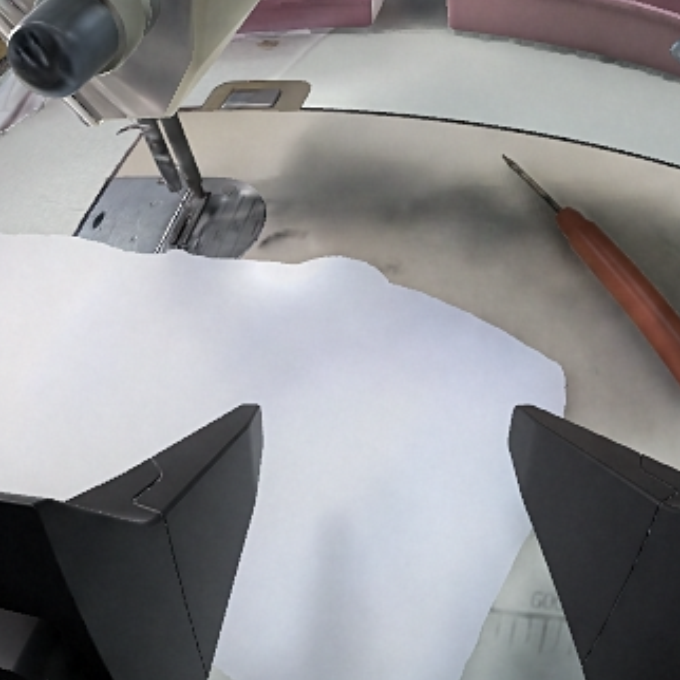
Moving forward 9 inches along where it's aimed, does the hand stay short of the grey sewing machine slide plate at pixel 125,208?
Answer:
No.
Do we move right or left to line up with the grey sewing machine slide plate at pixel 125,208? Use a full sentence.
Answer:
To center on the grey sewing machine slide plate at pixel 125,208, the arm must translate left.
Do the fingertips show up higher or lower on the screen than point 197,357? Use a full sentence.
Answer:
In the photo, the fingertips appear lower than point 197,357.
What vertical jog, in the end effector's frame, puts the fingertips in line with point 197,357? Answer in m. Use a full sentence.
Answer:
For the arm to point straight at point 197,357, its up/down shift in the tool frame is 0.012 meters down.
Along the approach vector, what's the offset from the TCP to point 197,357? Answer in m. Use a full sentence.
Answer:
Along the tool axis, point 197,357 sits beyond the tool tip by 0.073 meters.
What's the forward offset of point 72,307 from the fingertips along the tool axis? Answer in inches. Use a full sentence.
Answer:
The fingertips would draw even with point 72,307 after a forward move of 3.9 inches.
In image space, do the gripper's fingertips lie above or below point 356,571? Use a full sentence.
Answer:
The gripper's fingertips appear above point 356,571 in the picture.
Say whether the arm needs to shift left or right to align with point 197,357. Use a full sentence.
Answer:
Horizontally, point 197,357 is offset from the gripper to the left.
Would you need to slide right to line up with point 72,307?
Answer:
No.
